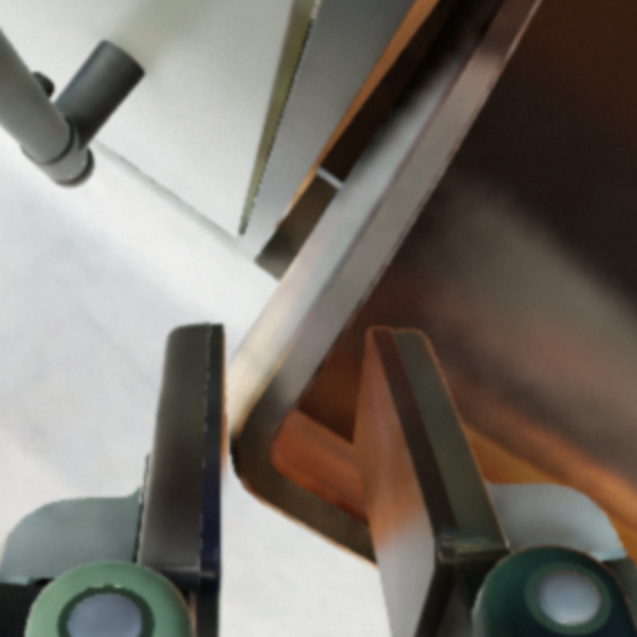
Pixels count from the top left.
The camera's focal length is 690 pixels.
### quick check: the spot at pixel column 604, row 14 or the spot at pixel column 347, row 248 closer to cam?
The spot at pixel column 347, row 248.

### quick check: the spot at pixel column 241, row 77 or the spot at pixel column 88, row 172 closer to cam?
The spot at pixel column 241, row 77.

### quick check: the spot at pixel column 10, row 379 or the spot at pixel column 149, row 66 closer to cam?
The spot at pixel column 149, row 66.

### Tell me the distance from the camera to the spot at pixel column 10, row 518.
394mm.

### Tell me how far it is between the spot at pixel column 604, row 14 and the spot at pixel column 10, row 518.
423mm.

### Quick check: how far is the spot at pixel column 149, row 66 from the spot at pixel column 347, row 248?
105mm.

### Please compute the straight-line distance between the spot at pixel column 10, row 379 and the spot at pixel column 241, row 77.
328mm.

